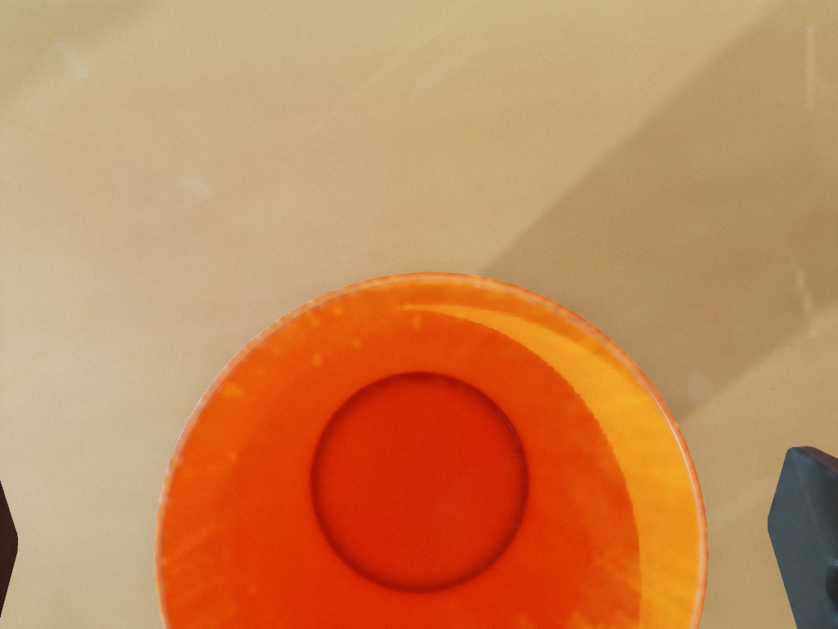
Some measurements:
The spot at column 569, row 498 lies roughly 7.1cm from the fingertips.
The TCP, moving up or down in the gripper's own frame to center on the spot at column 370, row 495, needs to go 6.1cm down.
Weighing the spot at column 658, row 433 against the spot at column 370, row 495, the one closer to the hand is the spot at column 658, row 433.
